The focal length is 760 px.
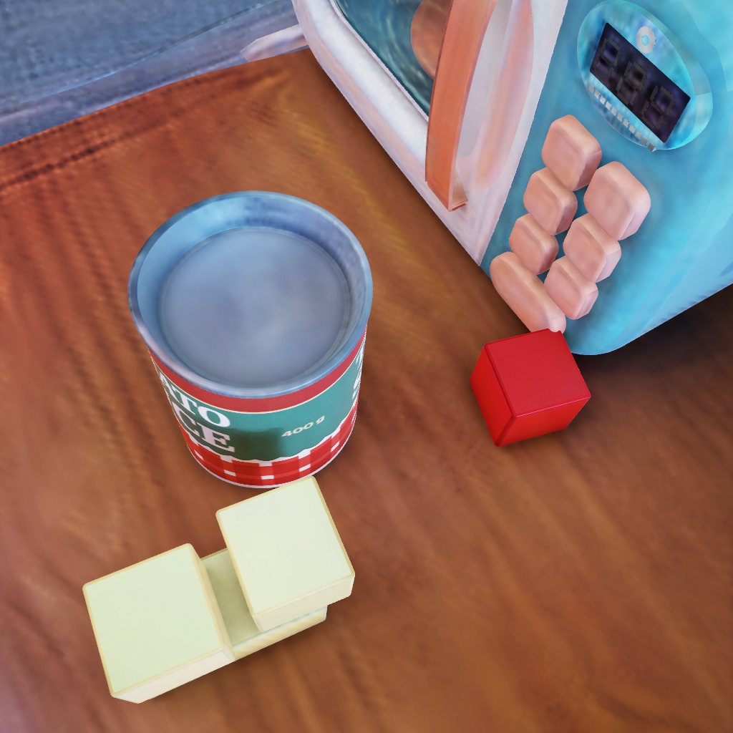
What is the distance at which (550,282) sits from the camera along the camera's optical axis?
257 millimetres

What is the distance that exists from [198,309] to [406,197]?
143 millimetres

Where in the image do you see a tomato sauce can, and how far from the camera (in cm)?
(209, 303), 21.9 cm

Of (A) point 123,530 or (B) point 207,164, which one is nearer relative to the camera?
(A) point 123,530

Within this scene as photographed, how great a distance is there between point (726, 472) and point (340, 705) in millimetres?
163

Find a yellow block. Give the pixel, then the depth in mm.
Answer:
(151,644), 189 mm

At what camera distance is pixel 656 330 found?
1.012 feet

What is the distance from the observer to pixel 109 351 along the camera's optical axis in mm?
289

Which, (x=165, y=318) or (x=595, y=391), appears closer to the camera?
(x=165, y=318)

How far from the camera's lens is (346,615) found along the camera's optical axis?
25.1 cm

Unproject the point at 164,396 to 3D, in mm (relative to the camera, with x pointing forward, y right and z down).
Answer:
(282, -75, 11)

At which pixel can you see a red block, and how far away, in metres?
[540,371], 0.263 metres

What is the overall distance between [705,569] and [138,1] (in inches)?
17.32

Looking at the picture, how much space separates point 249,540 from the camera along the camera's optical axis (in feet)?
0.66

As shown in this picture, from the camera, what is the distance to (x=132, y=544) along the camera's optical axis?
25.7 cm

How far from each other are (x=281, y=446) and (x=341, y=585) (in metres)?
0.05

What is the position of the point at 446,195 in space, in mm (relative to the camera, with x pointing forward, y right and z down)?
(284, 30, -64)

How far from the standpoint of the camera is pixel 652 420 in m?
0.29

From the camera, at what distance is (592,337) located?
262mm

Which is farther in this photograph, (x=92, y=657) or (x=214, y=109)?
(x=214, y=109)
